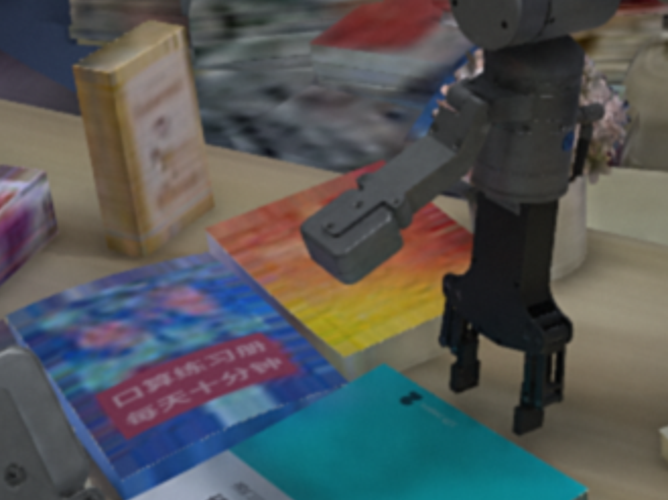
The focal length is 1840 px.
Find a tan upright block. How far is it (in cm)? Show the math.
Location: (135, 145)
Endpoints: (126, 32), (162, 245)
Size in the image = sqrt((162 - 126)^2 + (245 - 32)^2) = 216 px
Actual size: about 16.3 cm
Depth = focal length * actual size / size in the image = 1840 * 16.3 / 216 = 138.9 cm
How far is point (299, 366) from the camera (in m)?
1.18
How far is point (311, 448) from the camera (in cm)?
111.1
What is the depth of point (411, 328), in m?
1.20
